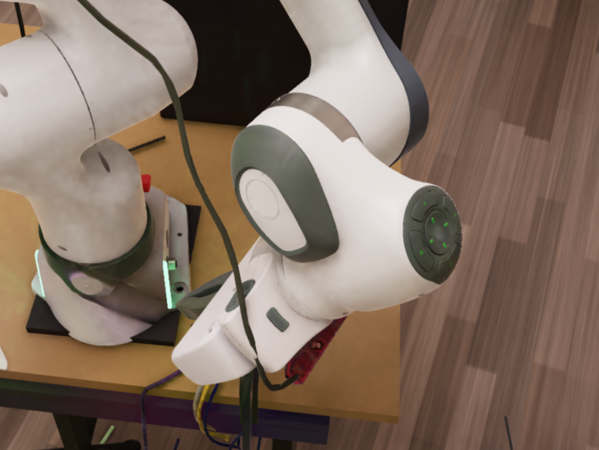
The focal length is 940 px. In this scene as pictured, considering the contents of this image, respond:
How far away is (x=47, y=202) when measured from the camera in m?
0.86

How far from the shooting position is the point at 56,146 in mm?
800

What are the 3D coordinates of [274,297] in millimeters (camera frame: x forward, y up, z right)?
(747, -58, -20)

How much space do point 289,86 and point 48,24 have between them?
0.44 m

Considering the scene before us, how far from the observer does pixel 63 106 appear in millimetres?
785

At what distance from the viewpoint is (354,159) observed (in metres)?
0.67

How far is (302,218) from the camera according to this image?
2.178ft

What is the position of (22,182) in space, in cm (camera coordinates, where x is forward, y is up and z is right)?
(81.4, 3.7, -24.0)

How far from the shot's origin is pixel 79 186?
85.8 centimetres

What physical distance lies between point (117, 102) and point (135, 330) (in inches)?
13.19

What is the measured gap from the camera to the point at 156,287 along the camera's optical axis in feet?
3.41

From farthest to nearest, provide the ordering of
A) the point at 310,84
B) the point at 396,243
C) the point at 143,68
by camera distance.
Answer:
the point at 143,68 → the point at 310,84 → the point at 396,243

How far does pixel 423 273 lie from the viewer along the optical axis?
660mm

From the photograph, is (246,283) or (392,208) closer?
(392,208)

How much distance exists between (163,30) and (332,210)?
0.27 metres

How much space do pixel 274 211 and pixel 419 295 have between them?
122 mm

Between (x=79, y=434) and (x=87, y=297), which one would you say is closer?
(x=87, y=297)
